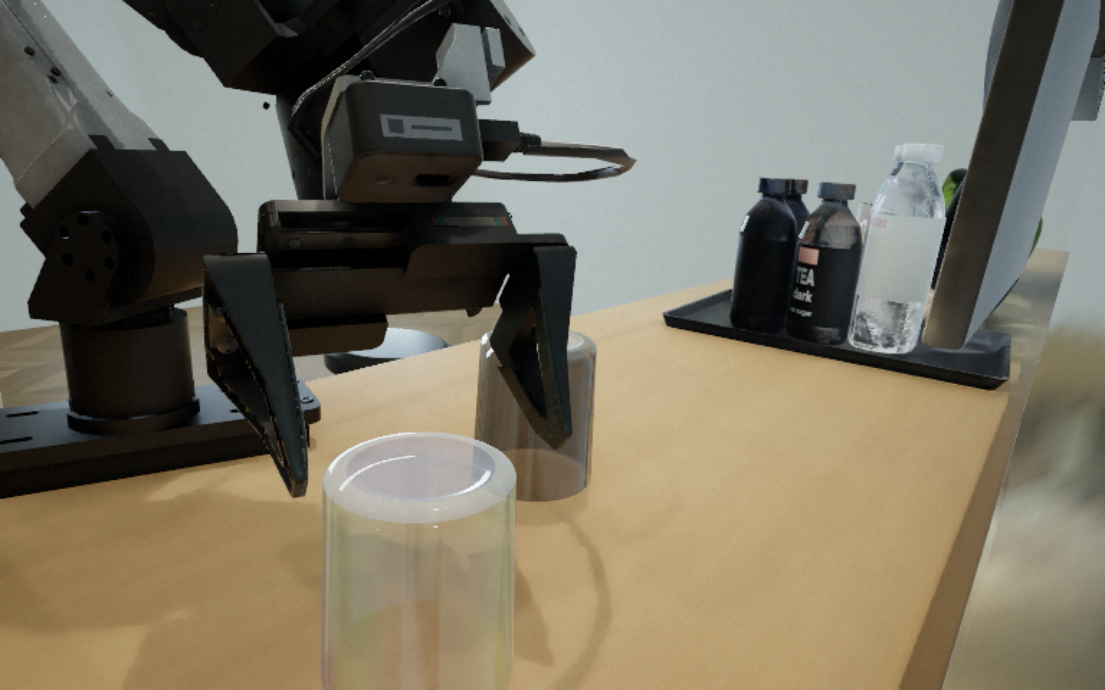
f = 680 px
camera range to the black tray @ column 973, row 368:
69.6 cm
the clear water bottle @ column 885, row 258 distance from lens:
71.0 cm
